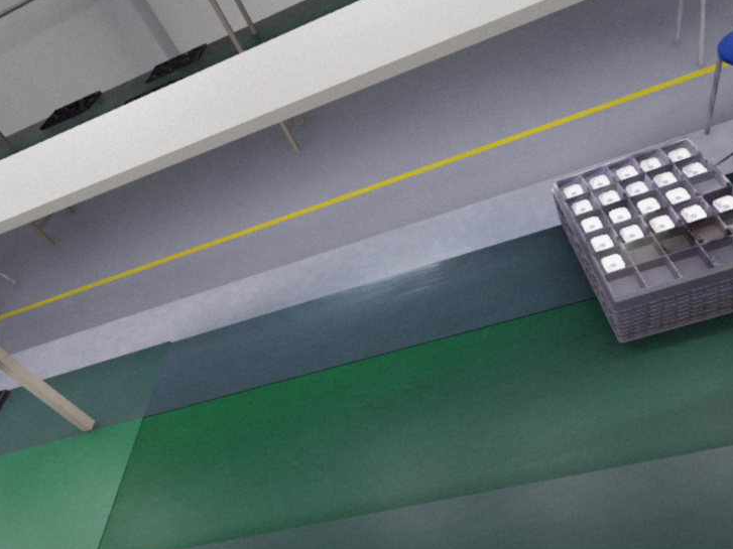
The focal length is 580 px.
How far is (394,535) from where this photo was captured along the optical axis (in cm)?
110.3

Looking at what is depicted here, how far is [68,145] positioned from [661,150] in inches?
49.73

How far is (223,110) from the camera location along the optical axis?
0.692 metres

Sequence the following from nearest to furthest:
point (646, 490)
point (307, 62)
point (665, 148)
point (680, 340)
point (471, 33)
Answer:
point (471, 33), point (307, 62), point (646, 490), point (680, 340), point (665, 148)

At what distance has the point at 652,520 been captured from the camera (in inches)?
37.23

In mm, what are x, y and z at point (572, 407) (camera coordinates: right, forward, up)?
(406, 1143, -263)

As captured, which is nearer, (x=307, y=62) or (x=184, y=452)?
(x=307, y=62)

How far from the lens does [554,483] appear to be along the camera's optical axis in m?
1.051

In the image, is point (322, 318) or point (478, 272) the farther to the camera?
point (322, 318)

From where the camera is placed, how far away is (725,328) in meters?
1.129

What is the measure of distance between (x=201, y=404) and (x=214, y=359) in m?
0.154

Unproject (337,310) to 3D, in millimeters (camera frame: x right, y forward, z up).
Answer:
(-82, 1625, -102)

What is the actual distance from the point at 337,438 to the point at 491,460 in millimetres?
363

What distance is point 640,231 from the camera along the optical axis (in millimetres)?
1239

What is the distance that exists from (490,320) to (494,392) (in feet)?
0.655

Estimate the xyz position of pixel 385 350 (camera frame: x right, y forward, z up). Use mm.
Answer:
(48, 1447, -189)

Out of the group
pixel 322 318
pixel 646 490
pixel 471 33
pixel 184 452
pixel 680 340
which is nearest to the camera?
pixel 471 33

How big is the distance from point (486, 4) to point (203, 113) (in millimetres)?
356

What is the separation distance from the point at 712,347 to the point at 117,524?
54.39 inches

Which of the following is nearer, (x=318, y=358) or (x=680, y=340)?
(x=680, y=340)

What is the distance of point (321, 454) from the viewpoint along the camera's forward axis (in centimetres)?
130.6

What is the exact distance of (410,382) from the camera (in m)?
1.348

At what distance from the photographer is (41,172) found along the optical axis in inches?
32.01
